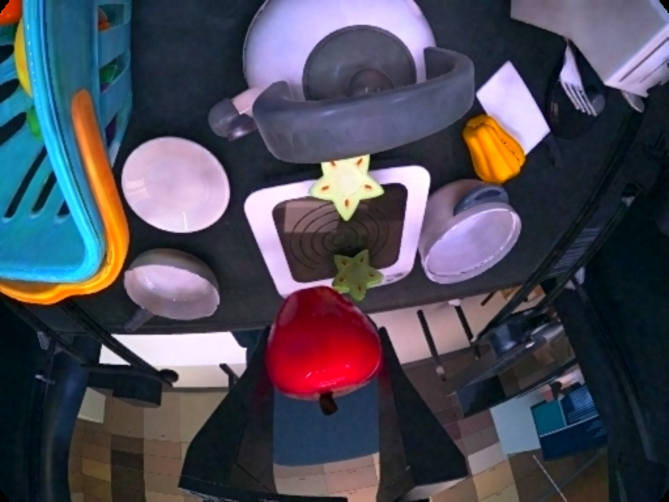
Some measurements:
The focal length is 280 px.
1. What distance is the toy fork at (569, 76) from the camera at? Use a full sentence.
Along the camera's viewing axis, the toy fork at (569, 76) is 11.4 cm out.
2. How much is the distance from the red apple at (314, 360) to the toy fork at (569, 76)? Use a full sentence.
In the real scene, the red apple at (314, 360) and the toy fork at (569, 76) are separated by 22.5 cm, point to point.
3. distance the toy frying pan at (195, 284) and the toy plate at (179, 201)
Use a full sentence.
The actual distance between the toy frying pan at (195, 284) and the toy plate at (179, 201) is close to 12.8 cm.
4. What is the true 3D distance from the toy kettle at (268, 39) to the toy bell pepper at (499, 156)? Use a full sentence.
The real-world distance between the toy kettle at (268, 39) and the toy bell pepper at (499, 156) is approximately 19.4 cm.
